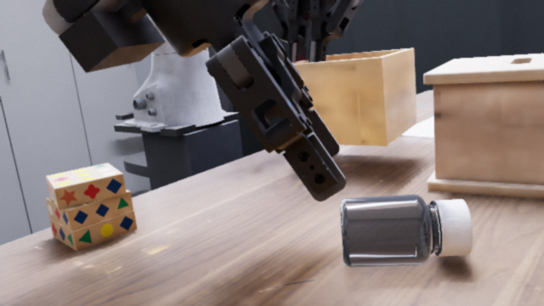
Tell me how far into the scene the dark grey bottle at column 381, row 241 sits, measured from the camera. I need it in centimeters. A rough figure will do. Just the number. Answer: 30
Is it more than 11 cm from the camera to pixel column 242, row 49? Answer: Yes.
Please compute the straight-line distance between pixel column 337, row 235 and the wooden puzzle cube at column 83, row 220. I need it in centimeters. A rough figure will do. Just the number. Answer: 21
